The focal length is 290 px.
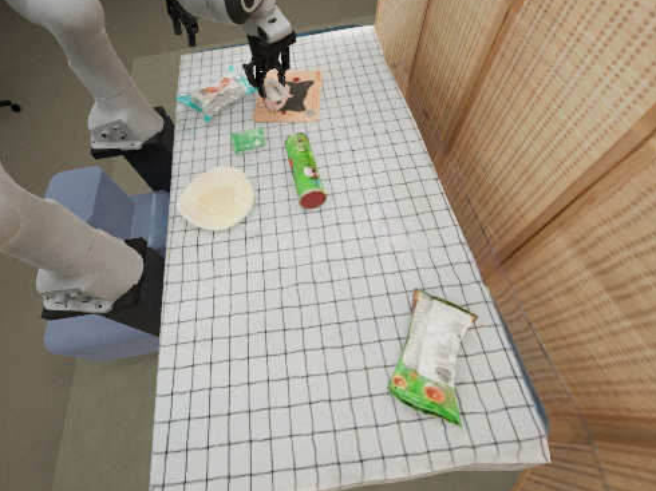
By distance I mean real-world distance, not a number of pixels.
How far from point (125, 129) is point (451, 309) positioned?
3.187ft

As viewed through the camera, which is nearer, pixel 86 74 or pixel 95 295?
pixel 95 295

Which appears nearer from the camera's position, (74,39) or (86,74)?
(74,39)

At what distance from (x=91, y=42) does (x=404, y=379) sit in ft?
3.14

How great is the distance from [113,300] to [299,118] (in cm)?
70.3

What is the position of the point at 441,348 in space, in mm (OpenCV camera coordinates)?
(206, 191, 559)

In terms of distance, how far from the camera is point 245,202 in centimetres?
75.6

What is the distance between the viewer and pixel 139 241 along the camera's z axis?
0.69 metres

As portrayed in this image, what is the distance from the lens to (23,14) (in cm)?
59.4

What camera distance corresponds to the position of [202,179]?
2.593ft

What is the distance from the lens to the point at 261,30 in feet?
2.14

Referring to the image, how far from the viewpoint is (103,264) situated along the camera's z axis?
564 millimetres

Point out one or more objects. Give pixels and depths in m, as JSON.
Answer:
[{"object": "green sachet", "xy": [240, 139], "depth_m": 0.870}, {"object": "green chip can", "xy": [303, 158], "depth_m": 0.741}, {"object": "cream bowl", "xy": [213, 206], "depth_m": 0.756}, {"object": "snack bag", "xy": [418, 372], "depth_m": 0.541}]

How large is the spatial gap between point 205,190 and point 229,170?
8.5 centimetres

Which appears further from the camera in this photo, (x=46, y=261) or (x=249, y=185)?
(x=249, y=185)

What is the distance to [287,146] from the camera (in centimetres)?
78.5

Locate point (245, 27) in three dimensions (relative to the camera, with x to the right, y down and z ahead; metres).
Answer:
(-0.194, -0.505, 0.675)

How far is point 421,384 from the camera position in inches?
21.13
